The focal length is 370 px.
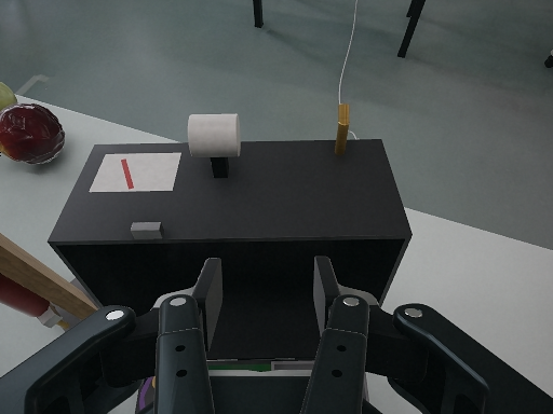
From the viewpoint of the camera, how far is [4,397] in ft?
0.272

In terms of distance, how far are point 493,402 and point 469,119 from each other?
1663 mm

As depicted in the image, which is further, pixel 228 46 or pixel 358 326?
pixel 228 46

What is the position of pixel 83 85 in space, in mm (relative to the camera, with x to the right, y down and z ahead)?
(-856, -539, 1642)

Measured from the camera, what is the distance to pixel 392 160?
1406 mm

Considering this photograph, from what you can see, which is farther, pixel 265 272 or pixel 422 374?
pixel 265 272

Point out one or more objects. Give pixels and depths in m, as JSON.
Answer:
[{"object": "dark red pomegranate", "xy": [44, 135], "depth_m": 0.435}]

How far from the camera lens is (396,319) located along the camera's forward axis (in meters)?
0.113

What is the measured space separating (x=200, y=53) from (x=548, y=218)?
1.579m

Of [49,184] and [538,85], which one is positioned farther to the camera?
[538,85]

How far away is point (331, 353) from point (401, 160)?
141.1 centimetres

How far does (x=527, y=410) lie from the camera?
79 millimetres

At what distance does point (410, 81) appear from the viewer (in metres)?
1.637

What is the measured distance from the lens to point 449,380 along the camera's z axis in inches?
3.82

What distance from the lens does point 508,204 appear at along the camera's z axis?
1.299m

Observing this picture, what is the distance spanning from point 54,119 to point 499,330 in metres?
0.553

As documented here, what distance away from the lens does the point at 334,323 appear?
0.108 metres

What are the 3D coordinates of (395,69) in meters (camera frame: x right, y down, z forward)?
(0.542, -0.625, 1.679)
